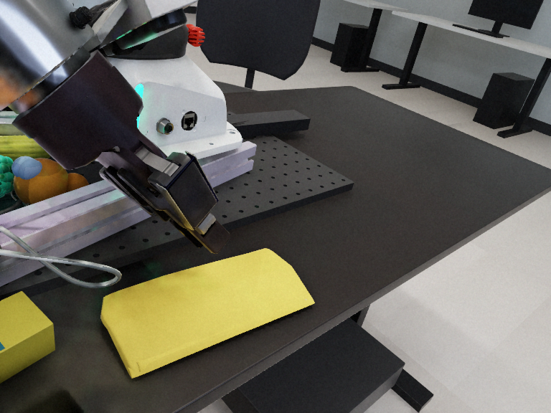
i need the depth for the yellow folded cloth @ (152, 307)
Answer in a sentence. Answer: The yellow folded cloth @ (152, 307) appears at a camera distance of 36.1 centimeters.
Identify whichever of the surface at (229, 21) and the surface at (305, 179) lies farther from the camera. Answer in a sentence. Answer: Of the surface at (229, 21) and the surface at (305, 179), the more remote from the camera is the surface at (229, 21).
At what distance from the camera does the surface at (186, 258) appear? Answer in a sentence. Answer: In this image, the depth of the surface at (186, 258) is roughly 45.1 centimeters.
Compare the depth of the surface at (473, 206) and the surface at (463, 392); which is closer to the camera? Answer in a sentence. Answer: Comparing the surface at (473, 206) and the surface at (463, 392), the smaller distance from the camera belongs to the surface at (473, 206).
Which is closer to where the photo was taken from, the surface at (20, 340) or the surface at (503, 208)? Answer in a sentence. Answer: Comparing how far the surface at (20, 340) and the surface at (503, 208) are from the camera, the nearer is the surface at (20, 340).
Estimate the true distance between the yellow folded cloth @ (152, 307) and the surface at (20, 340). Answer in a sentence. Answer: The yellow folded cloth @ (152, 307) and the surface at (20, 340) are 9.6 centimeters apart.
Any idea how far the surface at (229, 21) is from the surface at (463, 392)? Answer in a sentence. Answer: Between the surface at (229, 21) and the surface at (463, 392), the distance is 156.8 centimeters.
